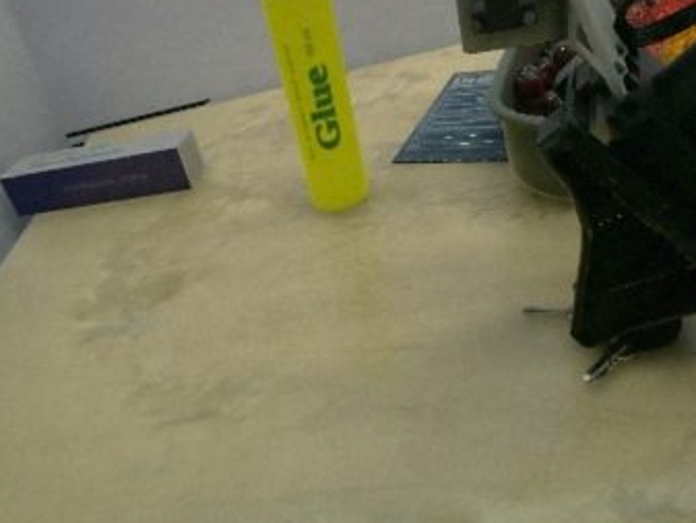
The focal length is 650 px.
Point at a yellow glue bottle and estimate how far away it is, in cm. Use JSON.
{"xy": [317, 46], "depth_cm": 42.7}
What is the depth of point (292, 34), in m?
0.42
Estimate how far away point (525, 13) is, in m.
0.23
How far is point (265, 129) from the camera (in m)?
0.68
